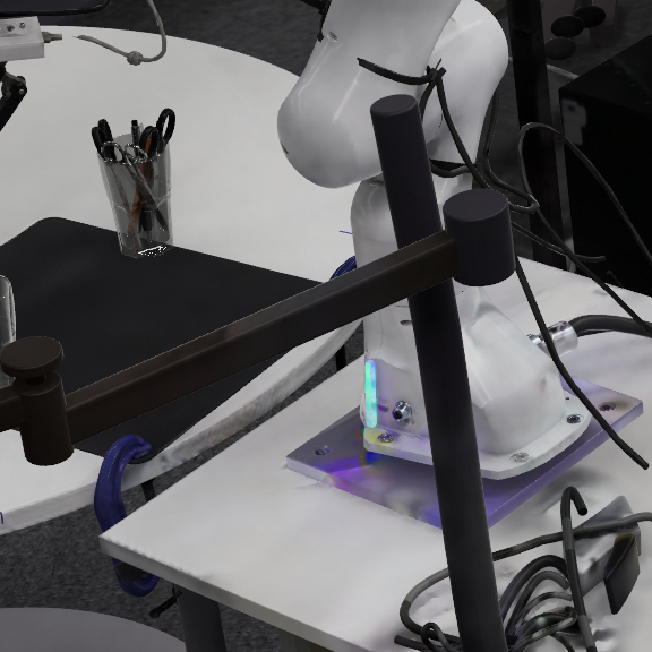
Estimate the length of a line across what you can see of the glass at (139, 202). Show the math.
Real size ≈ 6.4 cm
Endpoints: (111, 206), (170, 198)
Size in pixels = √((170 - 111)² + (206 - 198)²) = 60 px
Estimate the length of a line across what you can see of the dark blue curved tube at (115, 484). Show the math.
Real size ≈ 9.7 cm
Endpoints: (100, 527), (134, 434)
Size in pixels = √((134 - 100)² + (527 - 434)²) = 99 px
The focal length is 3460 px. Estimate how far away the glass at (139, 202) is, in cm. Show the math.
Distance = focal length · real size / size in pixels = 3460 · 6.4 / 60 = 369.1 cm
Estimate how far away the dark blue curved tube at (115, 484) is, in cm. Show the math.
Distance = focal length · real size / size in pixels = 3460 · 9.7 / 99 = 339.0 cm
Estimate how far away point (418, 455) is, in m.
3.18
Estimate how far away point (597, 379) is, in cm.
331.2
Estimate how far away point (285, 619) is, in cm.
306.2
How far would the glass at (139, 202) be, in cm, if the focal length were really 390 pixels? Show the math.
Distance = focal length · real size / size in pixels = 390 · 6.4 / 60 = 41.6 cm
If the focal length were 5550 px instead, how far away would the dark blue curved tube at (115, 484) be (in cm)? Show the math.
Distance = focal length · real size / size in pixels = 5550 · 9.7 / 99 = 543.8 cm
